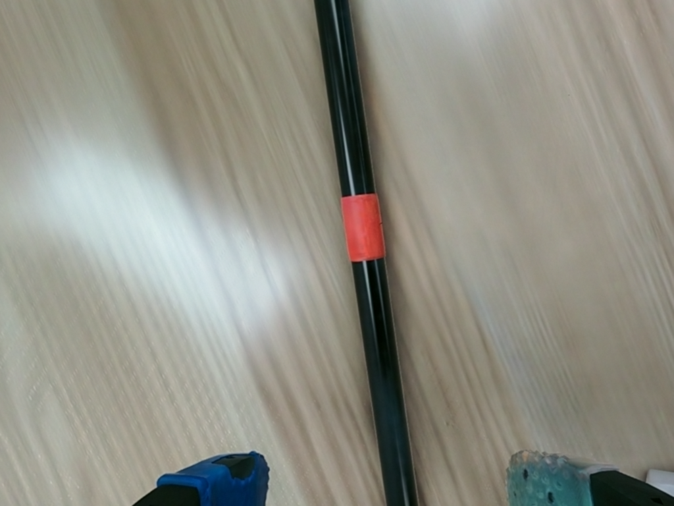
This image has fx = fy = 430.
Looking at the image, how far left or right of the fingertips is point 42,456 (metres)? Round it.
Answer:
Best guess: 0.13 m to the left.
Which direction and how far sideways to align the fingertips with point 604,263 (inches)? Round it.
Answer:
Close to 3 in to the right.
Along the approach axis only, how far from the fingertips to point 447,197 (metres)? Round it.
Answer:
Roughly 0.03 m ahead of the tips.
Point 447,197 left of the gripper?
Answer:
No.
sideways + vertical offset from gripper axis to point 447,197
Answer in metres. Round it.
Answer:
You'd move 0.02 m to the right and 0.08 m up.
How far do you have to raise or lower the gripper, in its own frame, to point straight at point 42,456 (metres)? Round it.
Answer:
You'd move 0.02 m down.
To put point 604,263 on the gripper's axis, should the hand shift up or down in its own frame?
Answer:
It's up in the gripper's frame.
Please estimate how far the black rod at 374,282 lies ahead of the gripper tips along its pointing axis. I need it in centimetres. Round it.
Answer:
Roughly 2 cm.
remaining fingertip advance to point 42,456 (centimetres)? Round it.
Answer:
Estimated 5 cm.
